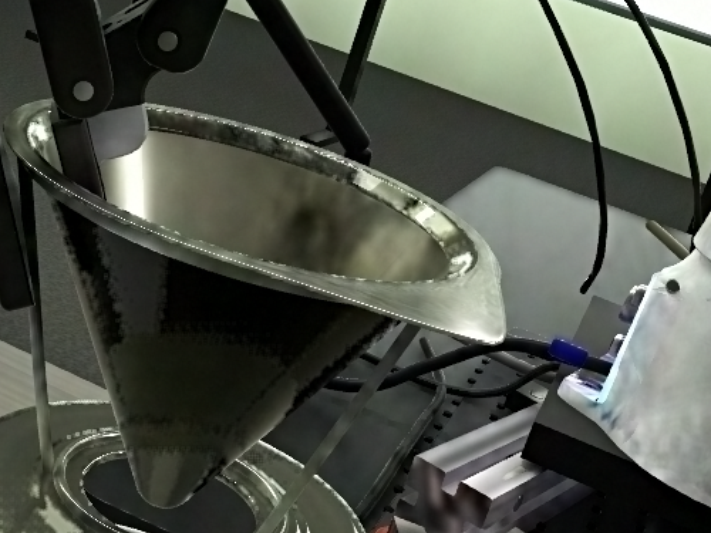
which is deeper the surface at (565, 248) or the surface at (670, 435)
A) the surface at (565, 248)
B) the surface at (670, 435)
-> A)
From the camera, how far is the surface at (225, 130)?
A) 33.6 centimetres
B) 23.2 centimetres
C) 48.7 centimetres
D) 70.5 centimetres
-> A)
Which one is more in the foreground, the surface at (609, 297) or the surface at (270, 439)?
A) the surface at (609, 297)
B) the surface at (270, 439)
-> B)
What's the distance from my viewpoint to the surface at (472, 525)?
A) 67.3 centimetres
B) 145.5 centimetres
-> A)
The surface at (610, 213) — depth?
A) 346.1 centimetres
B) 167.6 centimetres
-> B)
